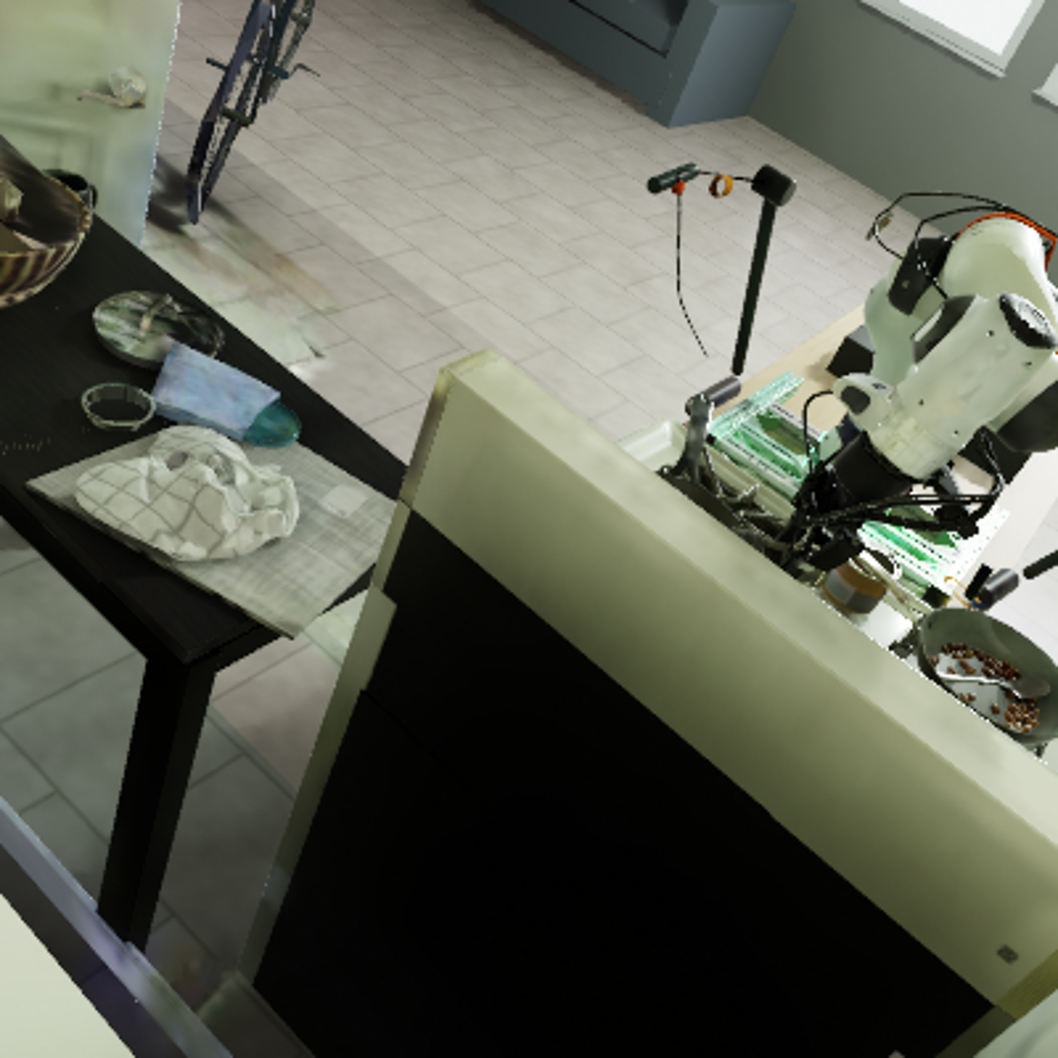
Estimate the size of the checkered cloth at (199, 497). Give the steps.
Real span ≈ 21.4 cm
Edges: (125, 460), (278, 536)
Apparent span = √((278 - 125)² + (536 - 460)²) = 171 px
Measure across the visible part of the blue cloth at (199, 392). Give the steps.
Real span ≈ 14.9 cm
Edges: (159, 374), (253, 417)
Apparent span = √((253 - 159)² + (417 - 374)²) = 103 px
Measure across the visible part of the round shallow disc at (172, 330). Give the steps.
Real span ≈ 18.3 cm
Edges: (95, 330), (218, 330)
Apparent span = 218 - 95 = 123 px
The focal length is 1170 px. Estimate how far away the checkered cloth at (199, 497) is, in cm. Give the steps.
Depth = focal length × real span / apparent span = 1170 × 21.4 / 171 = 146.4 cm
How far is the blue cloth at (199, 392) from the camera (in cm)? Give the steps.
Depth = focal length × real span / apparent span = 1170 × 14.9 / 103 = 169.3 cm
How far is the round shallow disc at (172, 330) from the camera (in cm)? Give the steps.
Depth = focal length × real span / apparent span = 1170 × 18.3 / 123 = 174.1 cm
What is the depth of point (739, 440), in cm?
208.8
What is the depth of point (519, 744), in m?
1.267
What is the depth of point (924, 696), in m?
1.001
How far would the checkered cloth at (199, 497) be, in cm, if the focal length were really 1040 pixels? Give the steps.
Depth = focal length × real span / apparent span = 1040 × 21.4 / 171 = 130.2 cm
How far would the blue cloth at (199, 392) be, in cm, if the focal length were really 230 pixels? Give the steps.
Depth = focal length × real span / apparent span = 230 × 14.9 / 103 = 33.3 cm
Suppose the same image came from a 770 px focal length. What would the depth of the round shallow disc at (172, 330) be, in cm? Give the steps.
Depth = focal length × real span / apparent span = 770 × 18.3 / 123 = 114.6 cm
